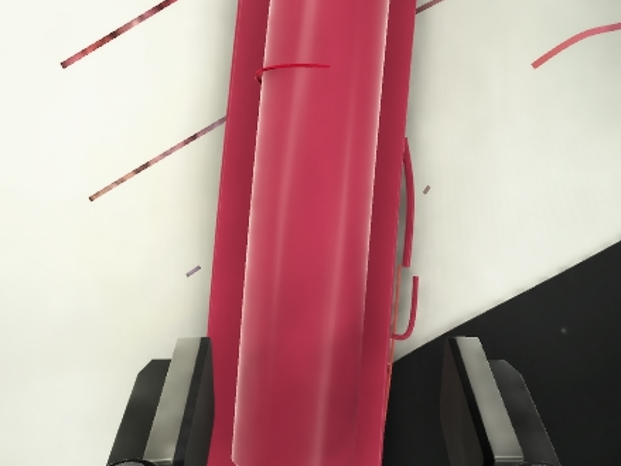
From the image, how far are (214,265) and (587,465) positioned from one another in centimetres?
10.4

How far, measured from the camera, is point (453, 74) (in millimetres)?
191

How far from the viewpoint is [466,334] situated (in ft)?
0.61

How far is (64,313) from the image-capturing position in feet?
0.62

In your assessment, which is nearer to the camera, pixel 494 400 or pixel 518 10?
pixel 494 400

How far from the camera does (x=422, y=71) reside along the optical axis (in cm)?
19.1

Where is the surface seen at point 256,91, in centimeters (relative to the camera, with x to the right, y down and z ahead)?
(-1.3, -3.4, 18.3)

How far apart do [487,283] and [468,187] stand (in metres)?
0.03

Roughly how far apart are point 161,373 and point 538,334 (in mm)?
94

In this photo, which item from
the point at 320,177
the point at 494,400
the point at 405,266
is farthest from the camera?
the point at 405,266

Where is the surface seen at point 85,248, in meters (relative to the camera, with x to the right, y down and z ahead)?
(-0.056, 0.004, 0.188)

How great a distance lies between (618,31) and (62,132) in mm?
143

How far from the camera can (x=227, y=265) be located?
18.2 centimetres

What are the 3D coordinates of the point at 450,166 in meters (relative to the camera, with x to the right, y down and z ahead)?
(0.035, -0.017, 0.190)

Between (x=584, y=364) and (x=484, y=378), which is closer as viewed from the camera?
(x=484, y=378)

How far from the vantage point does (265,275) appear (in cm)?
16.1

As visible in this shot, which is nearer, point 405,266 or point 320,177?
point 320,177

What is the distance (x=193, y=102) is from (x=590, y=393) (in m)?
0.12

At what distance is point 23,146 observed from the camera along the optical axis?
189mm

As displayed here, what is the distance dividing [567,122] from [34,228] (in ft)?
0.45

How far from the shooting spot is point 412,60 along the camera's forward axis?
0.19 m

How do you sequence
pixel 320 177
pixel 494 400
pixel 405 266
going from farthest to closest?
pixel 405 266 > pixel 320 177 > pixel 494 400

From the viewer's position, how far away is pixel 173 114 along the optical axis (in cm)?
19.0
